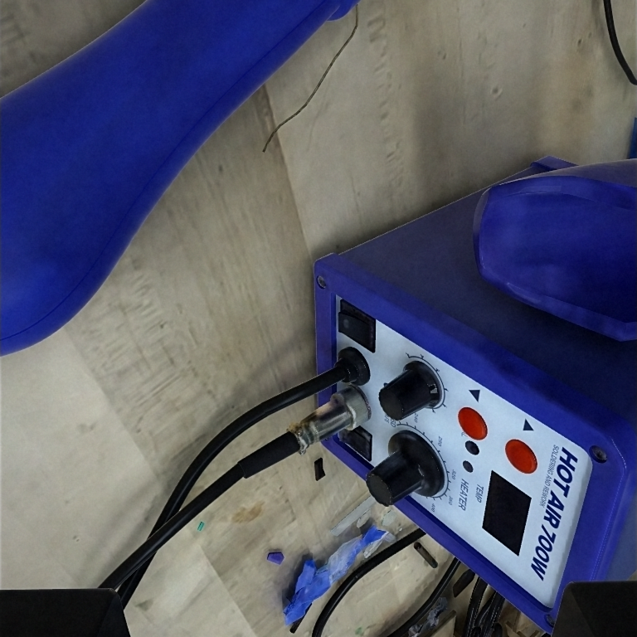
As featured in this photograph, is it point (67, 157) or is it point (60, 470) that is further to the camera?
point (60, 470)

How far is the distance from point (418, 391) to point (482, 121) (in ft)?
0.446

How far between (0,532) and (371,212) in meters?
0.181

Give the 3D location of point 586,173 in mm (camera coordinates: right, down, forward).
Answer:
(75, -40, 201)

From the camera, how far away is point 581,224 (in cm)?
23.1

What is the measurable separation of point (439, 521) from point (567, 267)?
114 millimetres

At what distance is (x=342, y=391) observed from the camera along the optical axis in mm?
290

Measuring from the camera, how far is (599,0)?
0.331 metres

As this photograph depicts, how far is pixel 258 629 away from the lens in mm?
388

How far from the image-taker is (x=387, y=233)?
0.966ft

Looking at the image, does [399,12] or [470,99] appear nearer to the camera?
[399,12]

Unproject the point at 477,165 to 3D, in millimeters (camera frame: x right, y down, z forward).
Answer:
(72, -70, 327)

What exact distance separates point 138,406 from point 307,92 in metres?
0.125

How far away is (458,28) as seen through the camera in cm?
27.9

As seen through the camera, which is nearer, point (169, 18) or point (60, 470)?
point (169, 18)

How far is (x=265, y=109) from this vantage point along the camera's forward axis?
237 mm

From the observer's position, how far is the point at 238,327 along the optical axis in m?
0.274
